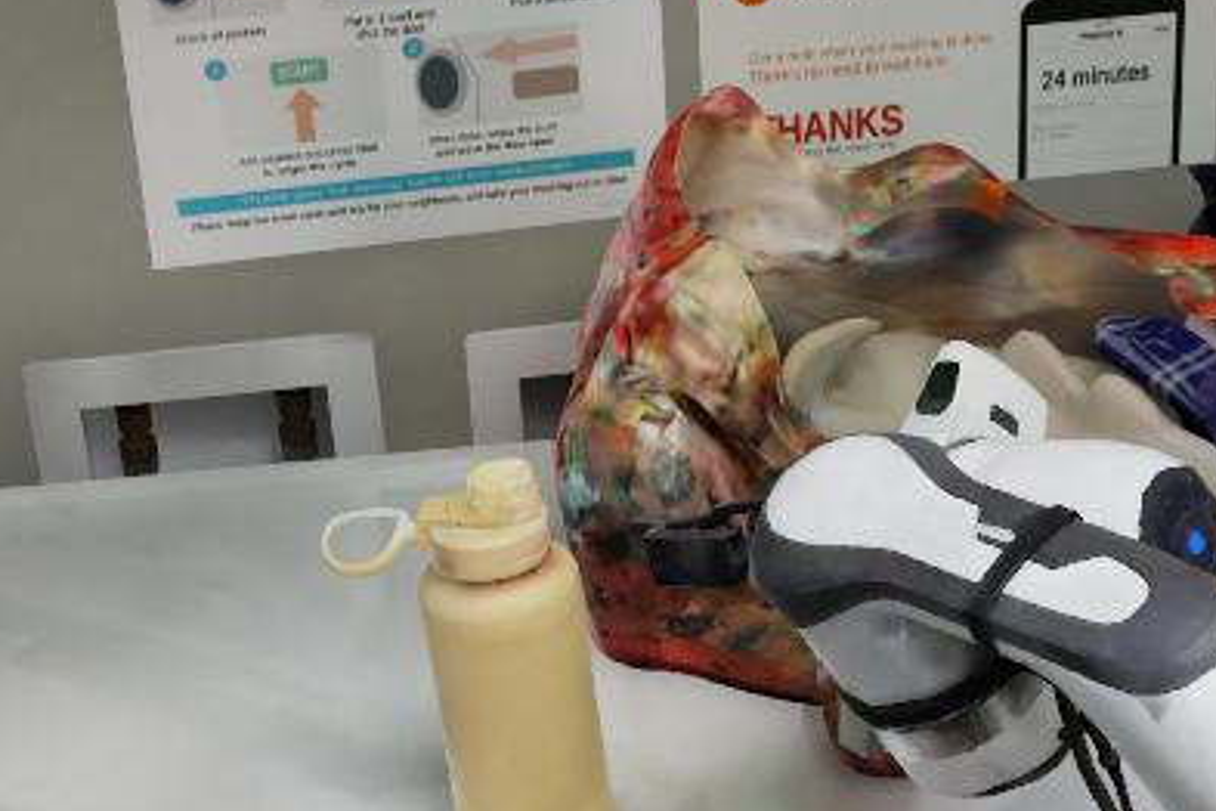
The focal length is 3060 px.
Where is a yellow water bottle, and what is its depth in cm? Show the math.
Pixel: (521, 756)
Endpoints: (443, 738), (599, 713)
Size in pixels = √((599 - 443)² + (738 - 713)²) = 158 px
Real size ≈ 9.0 cm
Depth = focal length · real size / size in pixels = 3060 · 9.0 / 158 = 174.3 cm
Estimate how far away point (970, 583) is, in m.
1.24
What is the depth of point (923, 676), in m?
1.32
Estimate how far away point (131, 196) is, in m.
2.33
